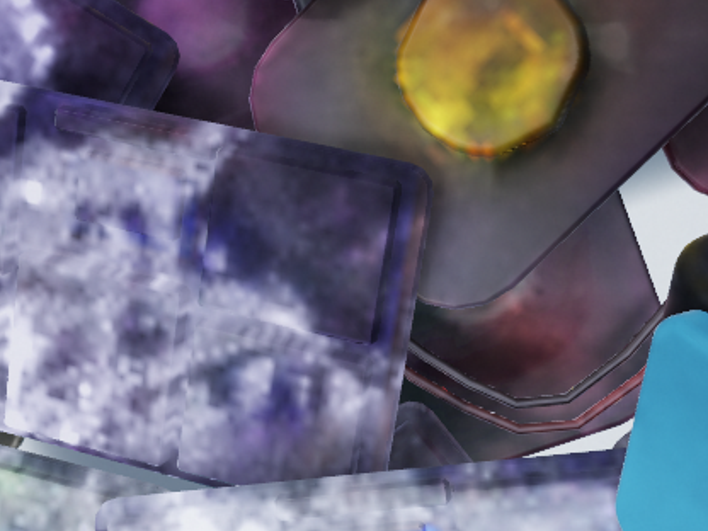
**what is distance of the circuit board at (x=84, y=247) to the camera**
176 mm

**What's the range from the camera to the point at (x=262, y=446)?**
174 mm

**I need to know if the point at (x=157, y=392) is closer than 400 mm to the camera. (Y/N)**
Y

